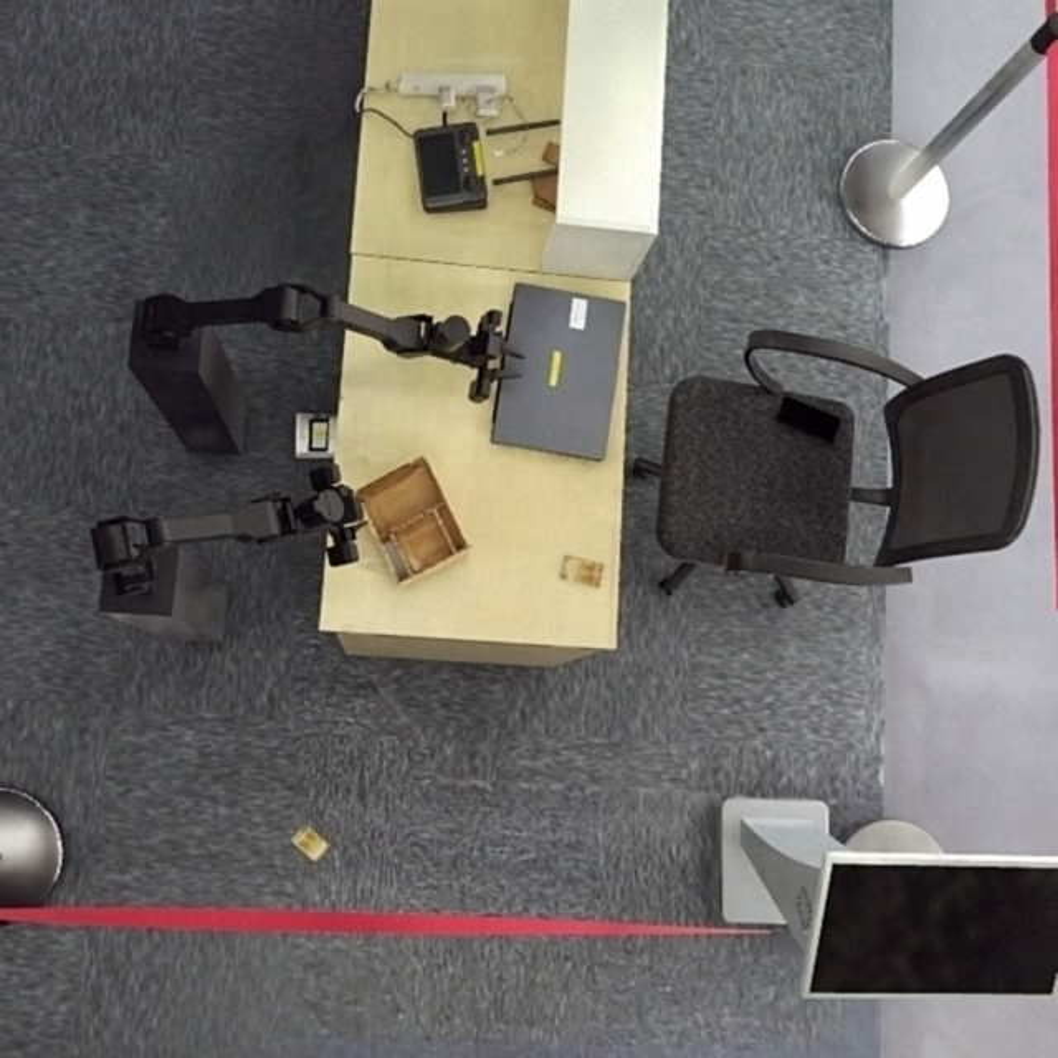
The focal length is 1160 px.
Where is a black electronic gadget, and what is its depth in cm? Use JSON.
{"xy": [450, 176], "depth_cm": 246.4}
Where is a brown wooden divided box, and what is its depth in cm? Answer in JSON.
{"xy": [409, 516], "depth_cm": 232.9}
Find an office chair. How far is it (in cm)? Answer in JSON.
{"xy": [953, 430], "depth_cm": 253.0}
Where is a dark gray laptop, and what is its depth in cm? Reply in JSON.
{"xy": [548, 407], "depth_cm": 242.9}
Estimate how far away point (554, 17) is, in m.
2.61
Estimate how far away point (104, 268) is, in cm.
313.1
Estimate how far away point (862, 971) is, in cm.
215.5
